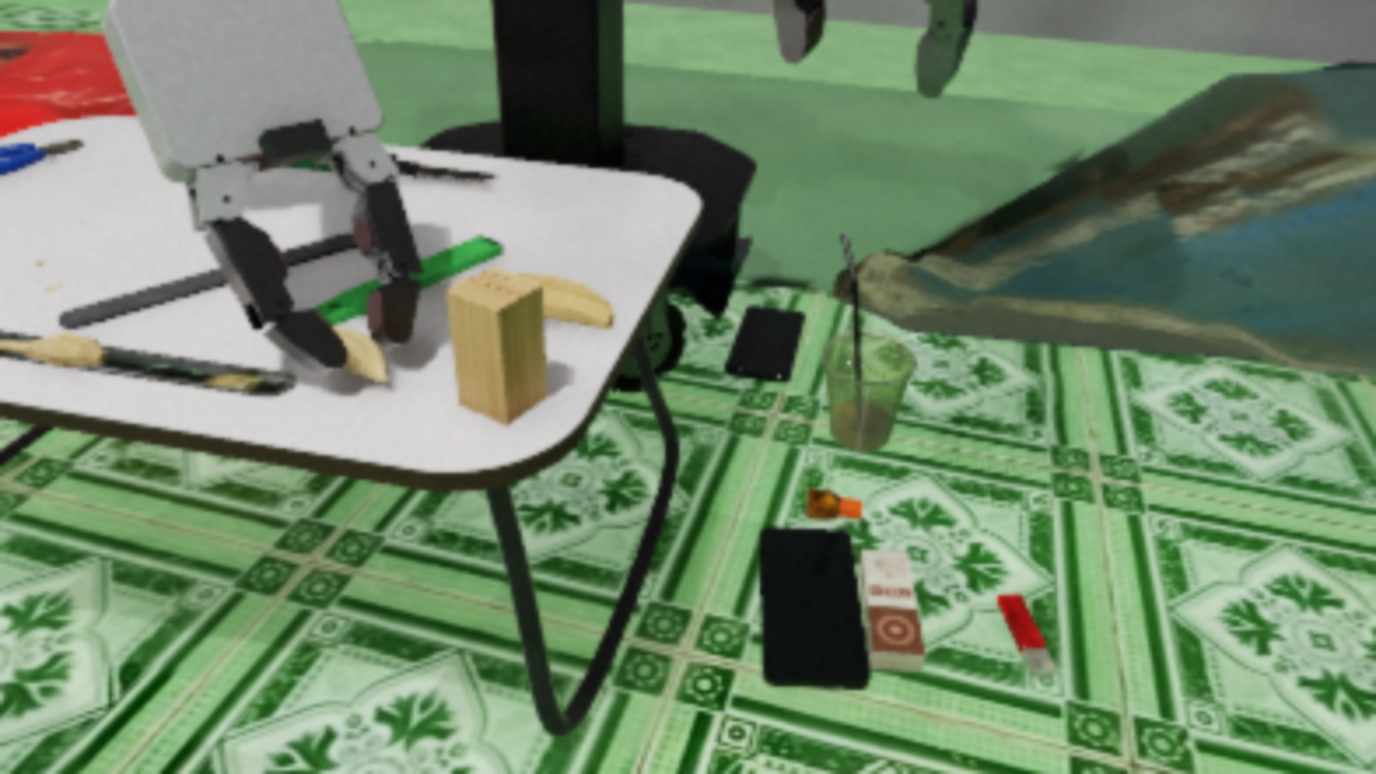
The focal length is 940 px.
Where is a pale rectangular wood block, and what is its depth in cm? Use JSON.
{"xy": [491, 369], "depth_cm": 65.9}
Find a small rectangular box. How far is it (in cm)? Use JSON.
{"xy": [884, 593], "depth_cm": 100.6}
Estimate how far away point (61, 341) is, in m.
0.713
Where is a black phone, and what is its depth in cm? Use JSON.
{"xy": [831, 625], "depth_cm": 98.0}
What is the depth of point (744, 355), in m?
1.439
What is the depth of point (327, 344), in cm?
67.8
